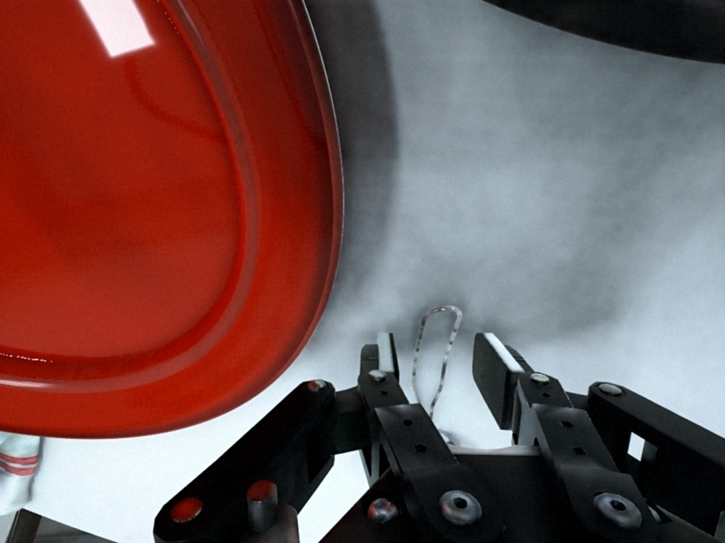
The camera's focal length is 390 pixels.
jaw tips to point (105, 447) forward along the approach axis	49 millimeters
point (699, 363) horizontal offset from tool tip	right by 125 millimeters
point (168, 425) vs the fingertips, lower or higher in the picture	lower
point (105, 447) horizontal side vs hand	left
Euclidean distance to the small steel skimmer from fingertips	29 millimeters
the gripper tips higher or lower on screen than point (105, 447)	higher
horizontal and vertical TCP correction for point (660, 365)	right by 109 millimeters and down by 11 millimeters
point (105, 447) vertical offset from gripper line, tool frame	down by 86 millimeters
